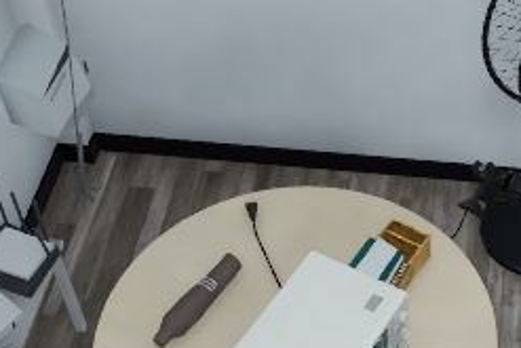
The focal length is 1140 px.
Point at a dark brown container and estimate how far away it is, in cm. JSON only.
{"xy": [195, 311], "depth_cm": 287.8}
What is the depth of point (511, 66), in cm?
379.7
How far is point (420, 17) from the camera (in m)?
3.677
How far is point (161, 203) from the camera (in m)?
4.147
